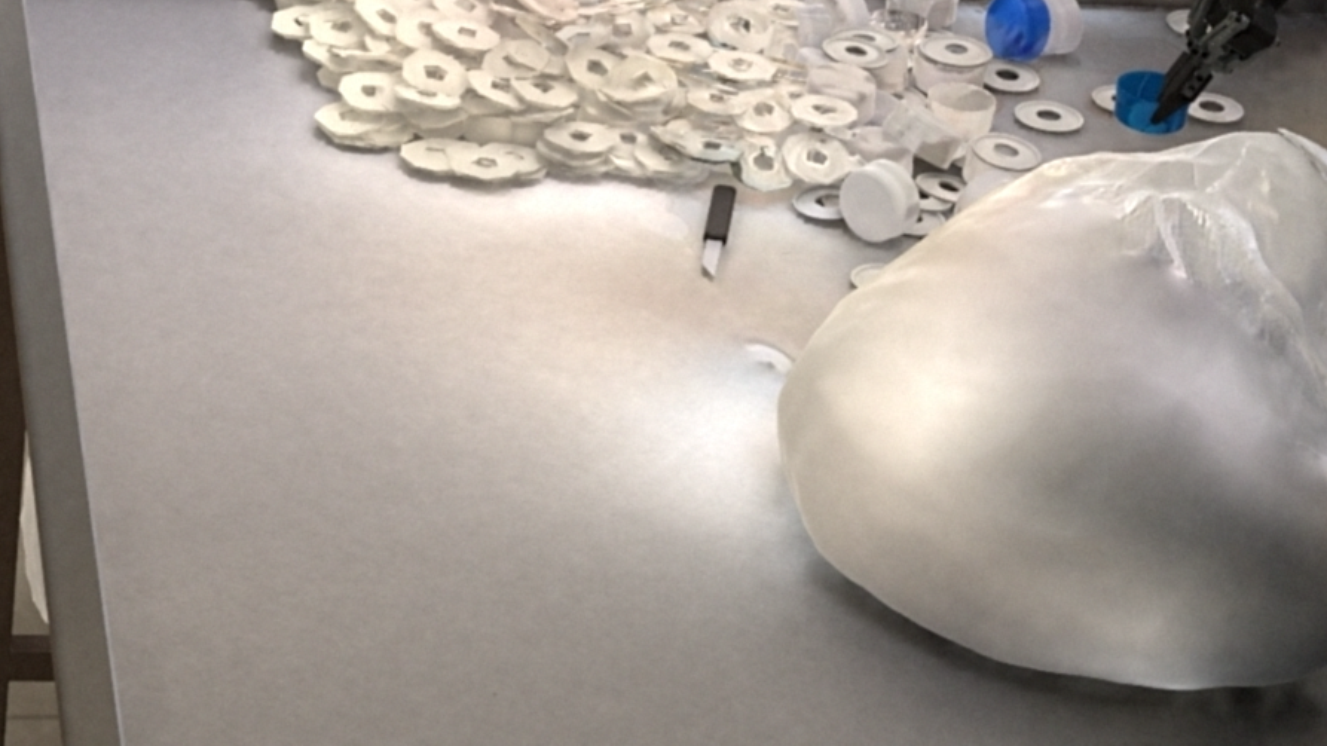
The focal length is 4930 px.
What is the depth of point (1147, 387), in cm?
323.5
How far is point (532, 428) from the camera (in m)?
3.37
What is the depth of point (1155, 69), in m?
4.04
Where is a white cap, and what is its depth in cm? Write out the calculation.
Location: (932, 130)
Edges: (891, 111), (955, 153)
Size in pixels = √((955 − 891)² + (153 − 111)²) = 77 px
Real size ≈ 5.9 cm
Depth = focal length × real size / size in pixels = 4930 × 5.9 / 77 = 377.8 cm
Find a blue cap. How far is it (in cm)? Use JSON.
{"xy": [1143, 83], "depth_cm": 385.1}
